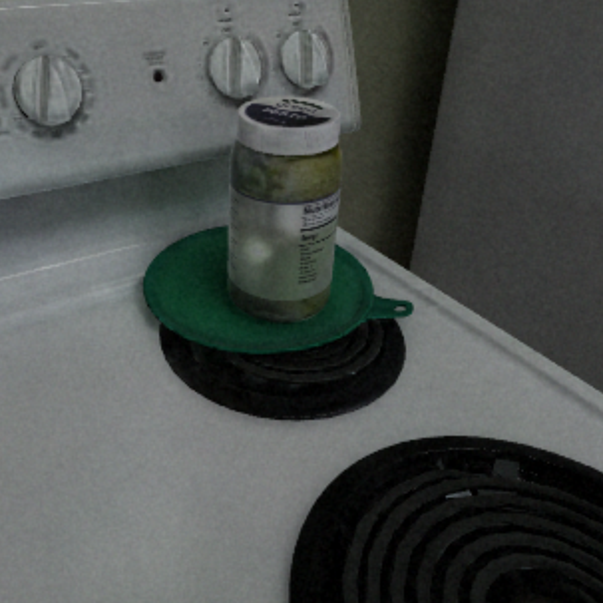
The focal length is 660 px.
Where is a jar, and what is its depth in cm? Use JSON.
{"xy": [263, 275], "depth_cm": 48.9}
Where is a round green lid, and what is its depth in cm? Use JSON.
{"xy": [198, 295], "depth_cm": 54.7}
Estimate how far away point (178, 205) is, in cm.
62.8
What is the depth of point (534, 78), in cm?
69.5
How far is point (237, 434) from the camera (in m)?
0.433
